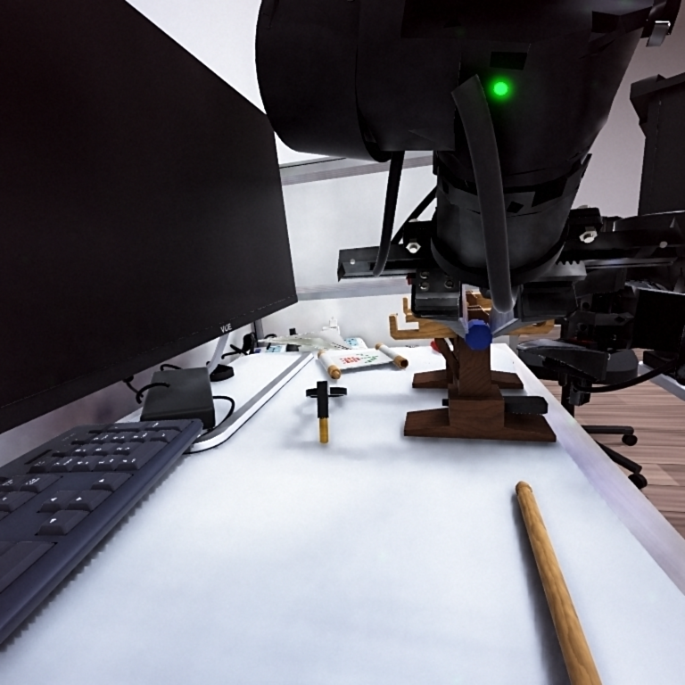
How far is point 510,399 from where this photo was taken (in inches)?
12.85

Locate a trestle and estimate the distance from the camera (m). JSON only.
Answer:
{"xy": [461, 423], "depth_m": 0.321}

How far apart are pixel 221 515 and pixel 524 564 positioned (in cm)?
18.8

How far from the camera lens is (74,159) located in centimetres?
27.6

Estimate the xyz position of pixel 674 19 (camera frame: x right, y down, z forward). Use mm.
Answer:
(81, -79, 91)

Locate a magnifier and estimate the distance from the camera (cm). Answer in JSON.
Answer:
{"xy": [322, 396], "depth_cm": 34.1}

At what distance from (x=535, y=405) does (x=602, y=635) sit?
0.178 meters

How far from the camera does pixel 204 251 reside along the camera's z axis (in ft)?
1.415

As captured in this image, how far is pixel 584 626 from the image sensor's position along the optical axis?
0.162m

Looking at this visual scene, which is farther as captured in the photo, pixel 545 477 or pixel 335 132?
pixel 545 477

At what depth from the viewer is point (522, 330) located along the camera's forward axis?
0.305 metres

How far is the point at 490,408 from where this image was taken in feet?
1.025

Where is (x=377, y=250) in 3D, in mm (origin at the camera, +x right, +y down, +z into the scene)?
(20, -53, 213)

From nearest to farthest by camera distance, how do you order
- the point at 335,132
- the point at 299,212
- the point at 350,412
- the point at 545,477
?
the point at 335,132 < the point at 545,477 < the point at 350,412 < the point at 299,212

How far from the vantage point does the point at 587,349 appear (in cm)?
32.5

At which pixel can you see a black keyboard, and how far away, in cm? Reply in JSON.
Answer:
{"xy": [56, 510], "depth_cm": 23.2}

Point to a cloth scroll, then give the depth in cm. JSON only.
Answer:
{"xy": [331, 367], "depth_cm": 52.1}

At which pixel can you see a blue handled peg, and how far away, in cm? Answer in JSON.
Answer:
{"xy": [479, 341], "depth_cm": 26.3}

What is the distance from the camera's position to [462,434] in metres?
0.324

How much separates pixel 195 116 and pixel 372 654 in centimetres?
50.9

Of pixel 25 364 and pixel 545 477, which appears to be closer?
pixel 25 364

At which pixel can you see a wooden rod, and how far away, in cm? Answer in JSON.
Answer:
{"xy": [573, 642], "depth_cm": 14.3}

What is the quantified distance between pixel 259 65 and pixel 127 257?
0.805 feet
